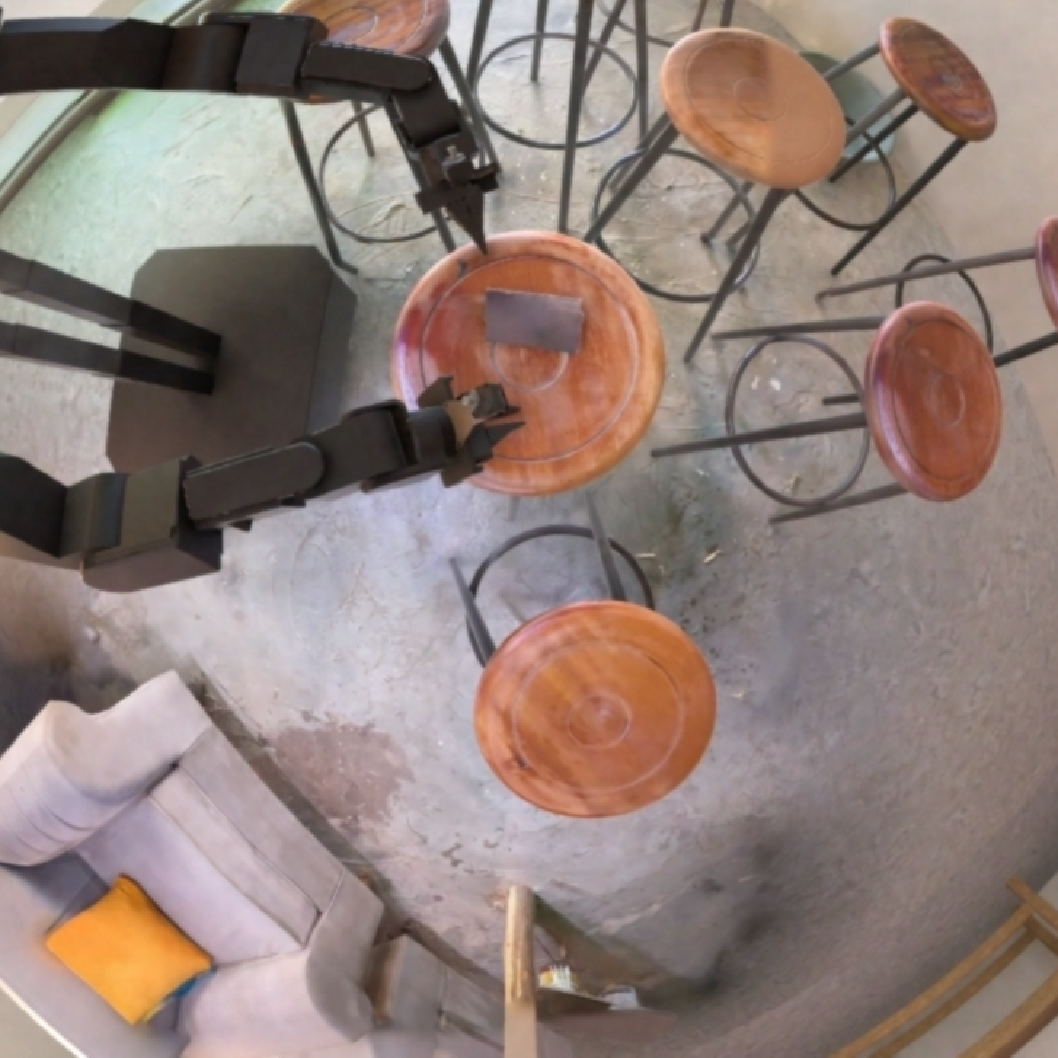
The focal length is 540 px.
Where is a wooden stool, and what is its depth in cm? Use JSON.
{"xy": [959, 106], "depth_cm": 62.7}
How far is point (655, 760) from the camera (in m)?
0.656
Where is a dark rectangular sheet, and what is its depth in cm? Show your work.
Position in the image: (536, 322)
Edges: (484, 314), (582, 326)
Span in pixels = √((582 - 484)² + (326 - 314)²) = 99 px
True span ≈ 11.6 cm
Depth = focal length · true span / span in pixels = 540 · 11.6 / 99 = 63.3 cm
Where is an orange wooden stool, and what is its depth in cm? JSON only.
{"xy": [635, 699], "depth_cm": 65.4}
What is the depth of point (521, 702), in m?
0.648
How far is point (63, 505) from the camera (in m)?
0.417
